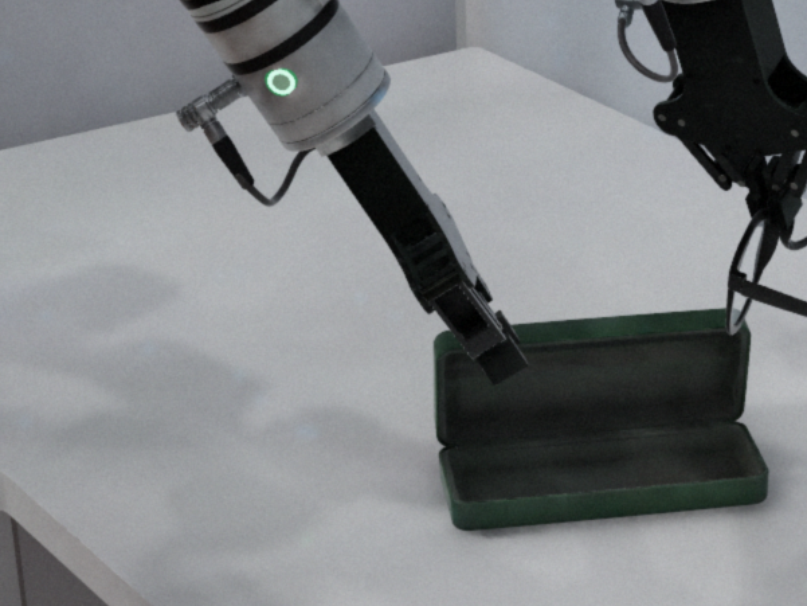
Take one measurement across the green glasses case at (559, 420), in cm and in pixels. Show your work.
Actual span ≈ 16.1 cm
Opposite edges: (436, 432), (745, 404)
Apparent span = √((745 − 436)² + (432 − 404)²) = 310 px
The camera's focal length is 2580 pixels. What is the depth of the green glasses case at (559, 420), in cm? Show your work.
Depth = focal length × actual span / apparent span = 2580 × 16.1 / 310 = 134.0 cm
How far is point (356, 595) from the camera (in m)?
1.22
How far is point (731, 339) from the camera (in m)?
1.33
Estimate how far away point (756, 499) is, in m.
1.30
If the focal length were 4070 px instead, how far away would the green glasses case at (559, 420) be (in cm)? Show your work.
Depth = focal length × actual span / apparent span = 4070 × 16.1 / 310 = 211.4 cm
